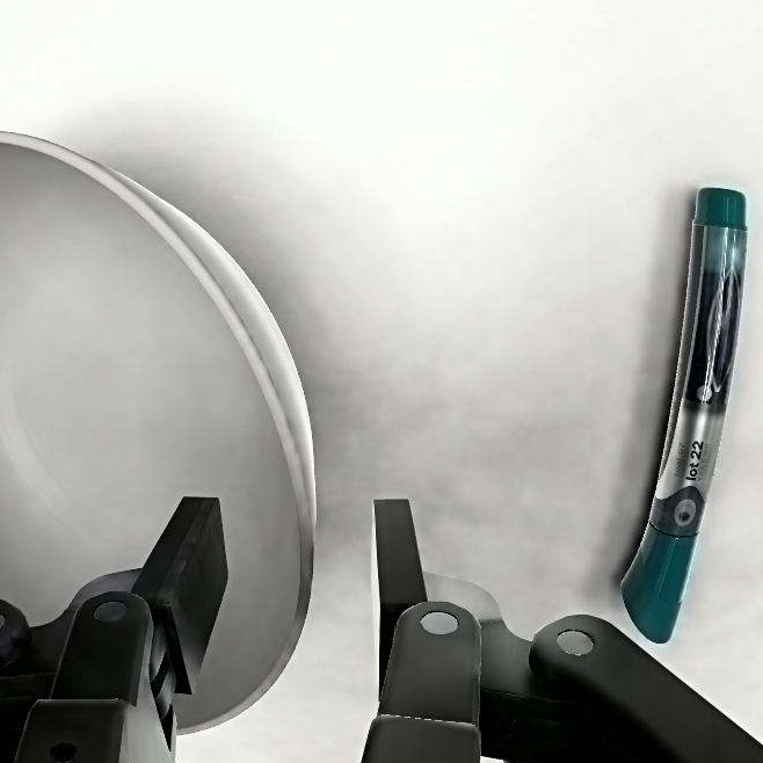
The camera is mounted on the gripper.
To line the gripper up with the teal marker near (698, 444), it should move ten centimetres right and one centimetre up.
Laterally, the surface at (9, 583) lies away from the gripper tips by twelve centimetres left.
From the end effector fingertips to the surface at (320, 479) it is six centimetres.
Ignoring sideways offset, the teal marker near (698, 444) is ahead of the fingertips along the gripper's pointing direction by two centimetres.
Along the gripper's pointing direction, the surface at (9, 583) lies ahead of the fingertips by five centimetres.
